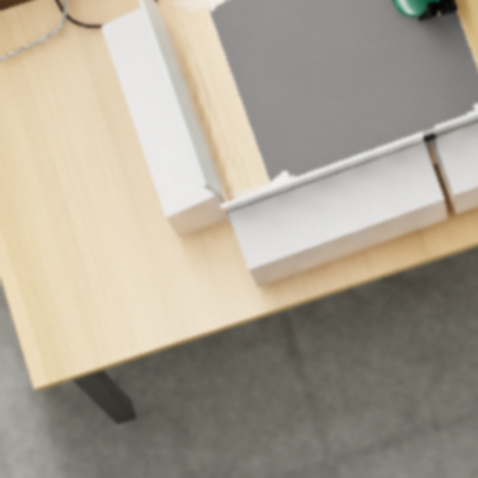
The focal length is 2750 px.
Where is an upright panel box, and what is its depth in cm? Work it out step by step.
Position in the image: (178, 157)
Endpoints: (130, 12), (203, 228)
Span in pixels = sqrt((203 - 130)**2 + (228 - 12)**2) = 228 px
Real span ~ 37.9 cm
Depth = focal length * real span / span in pixels = 2750 * 37.9 / 228 = 457.1 cm
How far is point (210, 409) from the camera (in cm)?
532.5
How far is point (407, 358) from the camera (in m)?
5.332
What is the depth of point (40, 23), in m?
4.736
